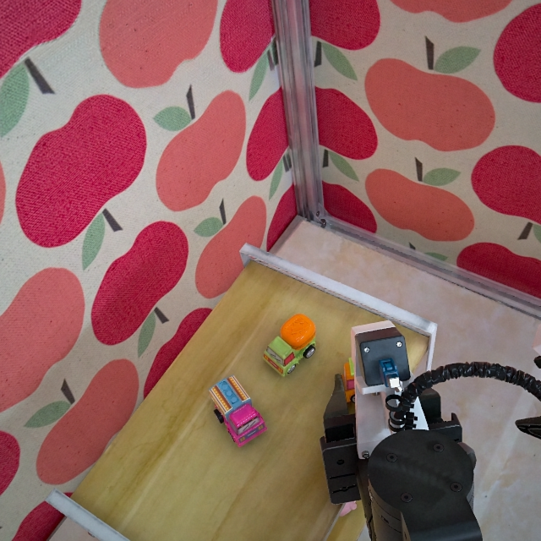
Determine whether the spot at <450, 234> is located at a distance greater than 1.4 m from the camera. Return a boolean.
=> False
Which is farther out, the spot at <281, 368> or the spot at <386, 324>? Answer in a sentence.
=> I'd go with the spot at <281, 368>.
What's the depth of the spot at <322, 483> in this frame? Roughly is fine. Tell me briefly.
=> About 0.51 m.
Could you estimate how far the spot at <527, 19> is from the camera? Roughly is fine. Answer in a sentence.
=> It's roughly 0.70 m from the lens.
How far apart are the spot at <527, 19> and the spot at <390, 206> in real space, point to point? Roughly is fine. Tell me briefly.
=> Around 0.41 m, point to point.
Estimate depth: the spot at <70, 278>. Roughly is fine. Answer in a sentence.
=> The spot at <70, 278> sits about 0.74 m away.
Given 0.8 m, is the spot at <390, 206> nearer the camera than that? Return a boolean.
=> False
